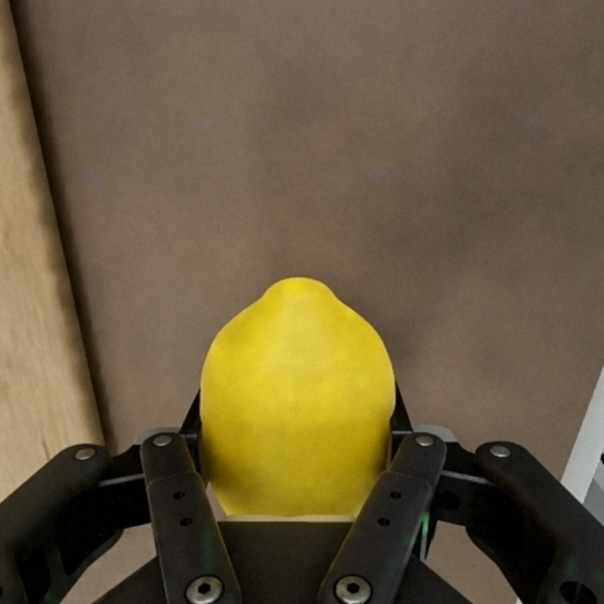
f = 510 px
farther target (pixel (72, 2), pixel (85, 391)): Pixel (85, 391)
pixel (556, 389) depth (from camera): 0.223 m
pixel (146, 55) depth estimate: 0.188 m
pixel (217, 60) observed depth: 0.188 m
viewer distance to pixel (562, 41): 0.182 m
